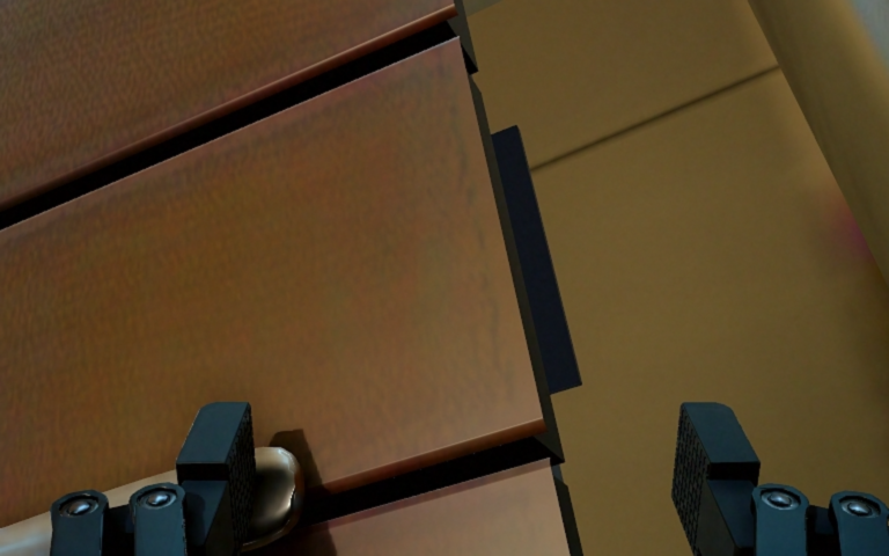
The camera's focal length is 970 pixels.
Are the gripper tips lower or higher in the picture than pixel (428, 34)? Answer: Lower
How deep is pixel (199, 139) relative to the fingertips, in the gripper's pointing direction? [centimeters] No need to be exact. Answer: Approx. 7 centimeters
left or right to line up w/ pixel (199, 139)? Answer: Left
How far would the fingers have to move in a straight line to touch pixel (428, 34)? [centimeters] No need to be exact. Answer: Approx. 9 centimeters
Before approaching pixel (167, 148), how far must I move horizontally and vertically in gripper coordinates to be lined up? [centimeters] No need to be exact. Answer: Left 6 centimeters, then up 3 centimeters
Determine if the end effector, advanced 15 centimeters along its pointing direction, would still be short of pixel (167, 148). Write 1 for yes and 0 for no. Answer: 0
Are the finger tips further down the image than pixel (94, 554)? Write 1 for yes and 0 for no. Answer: 0
